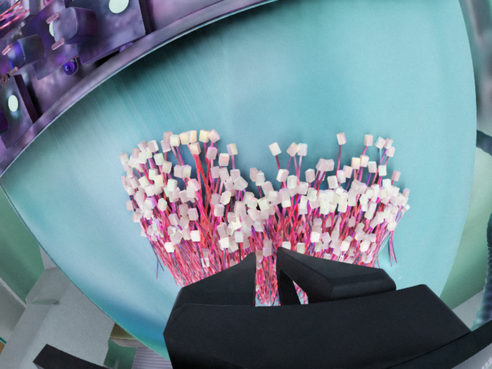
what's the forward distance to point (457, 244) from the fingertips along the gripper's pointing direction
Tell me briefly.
3.0 cm more.
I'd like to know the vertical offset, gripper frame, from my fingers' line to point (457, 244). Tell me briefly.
A correction of 2.5 cm down.
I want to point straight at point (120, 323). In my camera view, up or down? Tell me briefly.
Shift down, then it points at point (120, 323).
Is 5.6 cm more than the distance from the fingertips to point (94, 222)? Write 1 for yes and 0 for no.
0
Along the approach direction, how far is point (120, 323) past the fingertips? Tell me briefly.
About 6.3 cm.
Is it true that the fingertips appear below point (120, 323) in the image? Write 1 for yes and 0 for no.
0.
